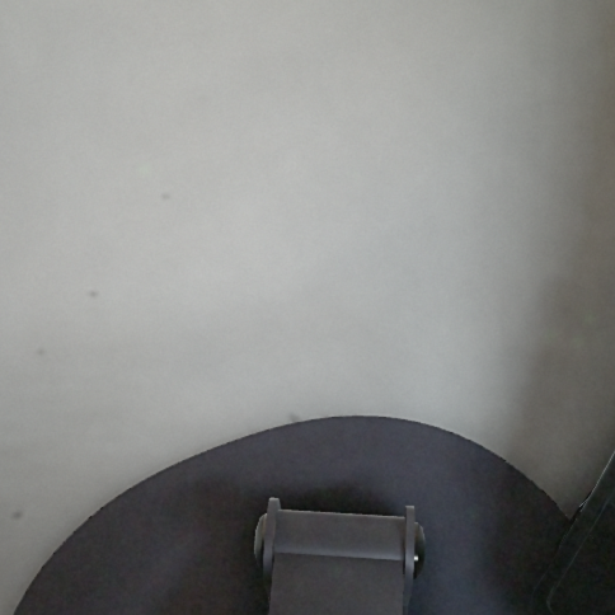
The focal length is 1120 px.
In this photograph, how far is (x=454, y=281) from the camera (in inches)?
6.46

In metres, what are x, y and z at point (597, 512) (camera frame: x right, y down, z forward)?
(0.033, 0.023, 0.129)

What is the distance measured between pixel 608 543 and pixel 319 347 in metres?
0.050

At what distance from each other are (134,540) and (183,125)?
0.066 metres

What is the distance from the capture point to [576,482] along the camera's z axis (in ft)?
0.498

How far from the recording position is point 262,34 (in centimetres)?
18.3

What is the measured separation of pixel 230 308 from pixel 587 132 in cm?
6.2

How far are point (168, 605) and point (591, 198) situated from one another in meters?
0.085

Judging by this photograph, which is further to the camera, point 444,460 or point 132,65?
point 132,65

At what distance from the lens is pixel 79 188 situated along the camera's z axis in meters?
0.172

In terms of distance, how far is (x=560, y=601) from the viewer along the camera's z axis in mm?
133

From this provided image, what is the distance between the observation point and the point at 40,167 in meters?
0.174

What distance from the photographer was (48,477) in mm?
154

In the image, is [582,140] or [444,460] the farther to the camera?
[582,140]

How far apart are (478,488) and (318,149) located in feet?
0.191

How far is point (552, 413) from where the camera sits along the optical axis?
156 millimetres

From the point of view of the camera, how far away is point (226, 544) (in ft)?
0.486

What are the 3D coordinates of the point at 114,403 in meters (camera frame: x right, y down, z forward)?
(-0.027, 0.014, 0.158)

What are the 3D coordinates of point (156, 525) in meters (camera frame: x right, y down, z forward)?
(-0.020, 0.029, 0.149)

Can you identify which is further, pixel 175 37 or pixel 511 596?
pixel 175 37

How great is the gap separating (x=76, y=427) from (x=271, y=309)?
3.2 cm
